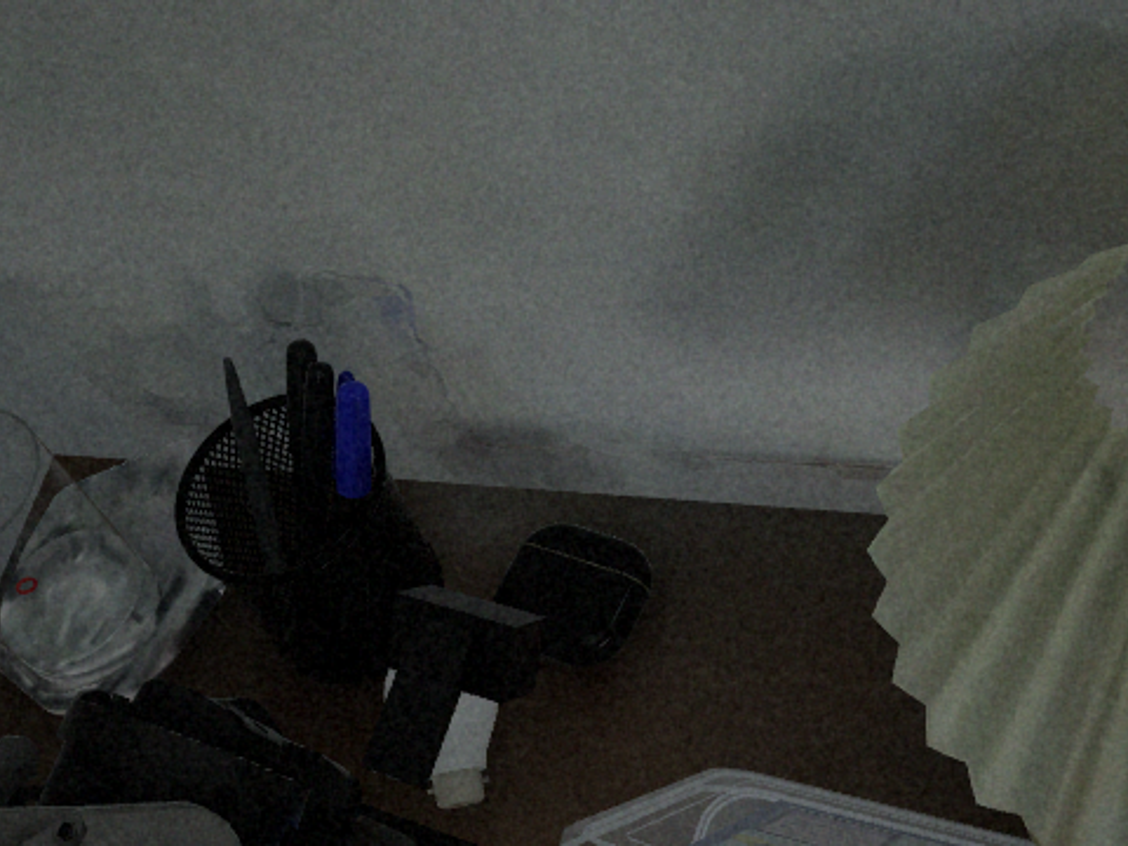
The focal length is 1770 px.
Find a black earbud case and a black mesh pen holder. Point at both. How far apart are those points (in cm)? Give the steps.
Black earbud case: at (591, 593), depth ≈ 70.9 cm
Black mesh pen holder: at (424, 555), depth ≈ 73.4 cm
Offset across the image ≈ 6.9 cm
Depth offset = 73.4 − 70.9 = 2.5 cm
Straight-line distance = √(offset across the image² + depth offset²) = √(6.9² + 2.5²) = 7.3 cm
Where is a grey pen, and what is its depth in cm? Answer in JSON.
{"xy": [250, 442], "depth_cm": 71.1}
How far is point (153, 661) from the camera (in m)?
0.76
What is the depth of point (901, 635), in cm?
53.2
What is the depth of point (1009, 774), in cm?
49.2
